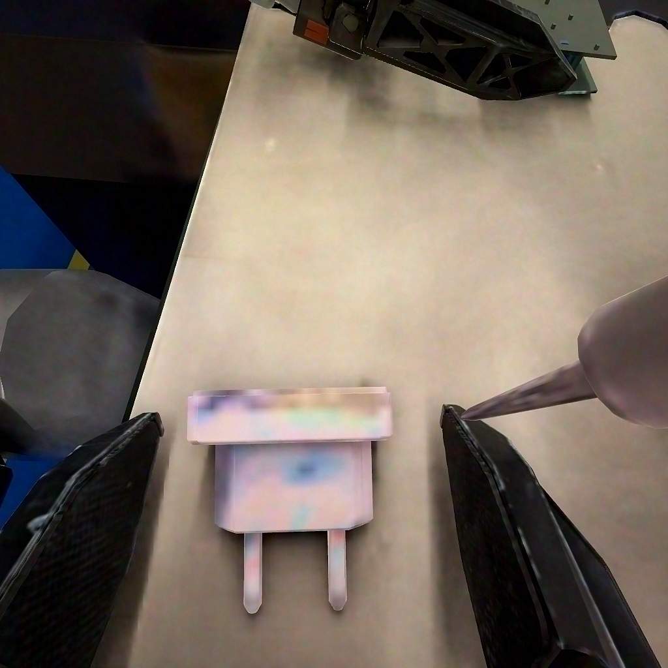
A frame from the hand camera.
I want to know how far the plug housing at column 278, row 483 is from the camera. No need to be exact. roughly 0.09 m
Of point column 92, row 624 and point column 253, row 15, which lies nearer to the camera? point column 92, row 624
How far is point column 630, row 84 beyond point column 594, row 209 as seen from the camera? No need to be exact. roughly 0.03 m
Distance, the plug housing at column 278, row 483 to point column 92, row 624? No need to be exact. roughly 0.04 m
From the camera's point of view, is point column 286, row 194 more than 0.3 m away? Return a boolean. false
